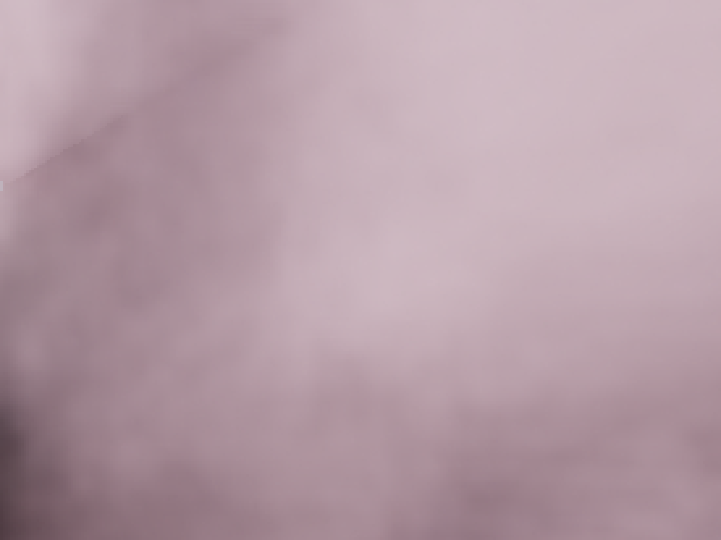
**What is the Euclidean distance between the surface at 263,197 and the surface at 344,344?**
They're about 0.4 inches apart.

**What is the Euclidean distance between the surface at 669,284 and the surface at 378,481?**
They're about 0.8 inches apart.

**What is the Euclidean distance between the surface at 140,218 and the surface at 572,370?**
They're about 1.0 inches apart.

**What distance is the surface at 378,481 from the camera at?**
Depth: 3.8 inches.

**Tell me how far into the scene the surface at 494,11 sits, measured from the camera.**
The camera is 3.3 inches from the surface at 494,11.

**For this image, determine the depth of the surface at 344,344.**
Close to 3.6 inches.

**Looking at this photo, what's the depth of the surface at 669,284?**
It's about 3.6 inches away.

